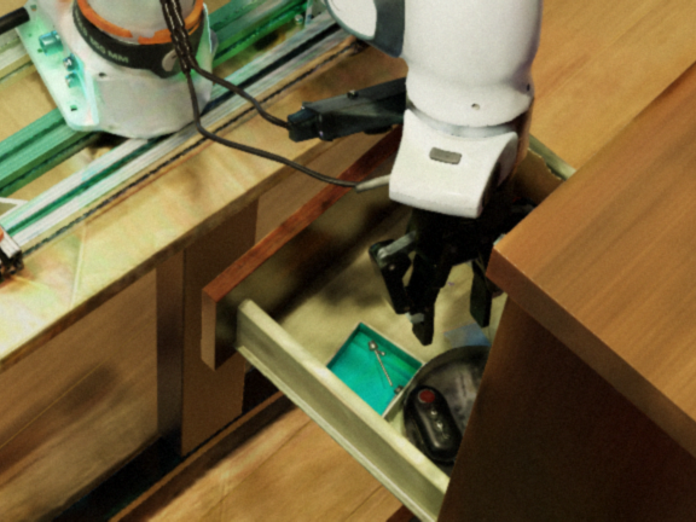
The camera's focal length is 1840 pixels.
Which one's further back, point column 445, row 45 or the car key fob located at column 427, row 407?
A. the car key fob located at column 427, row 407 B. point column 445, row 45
A
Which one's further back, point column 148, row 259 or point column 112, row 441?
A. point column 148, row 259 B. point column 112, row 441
B
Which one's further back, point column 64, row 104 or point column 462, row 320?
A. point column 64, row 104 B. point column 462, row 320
A
